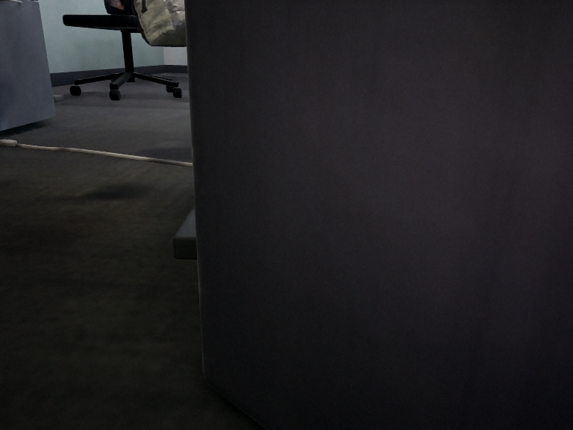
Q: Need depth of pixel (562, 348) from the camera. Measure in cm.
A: 17.7
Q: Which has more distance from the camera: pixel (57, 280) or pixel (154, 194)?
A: pixel (154, 194)
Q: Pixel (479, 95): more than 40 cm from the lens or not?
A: No
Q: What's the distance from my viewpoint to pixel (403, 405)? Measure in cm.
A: 23.9
